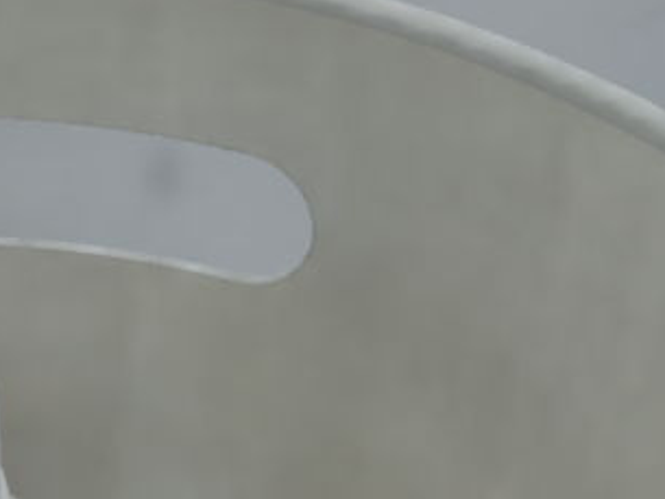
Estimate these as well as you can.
which nearer the point at [103, 399] or the point at [212, 22] ... the point at [212, 22]
depth at the point at [27, 1] ... 20.3 cm
the point at [264, 391] range from camera ... 22.6 cm
range to the point at [264, 138] ... 20.8 cm
the point at [223, 497] camera distance ... 23.7 cm
depth reading for the point at [413, 317] ... 21.1 cm
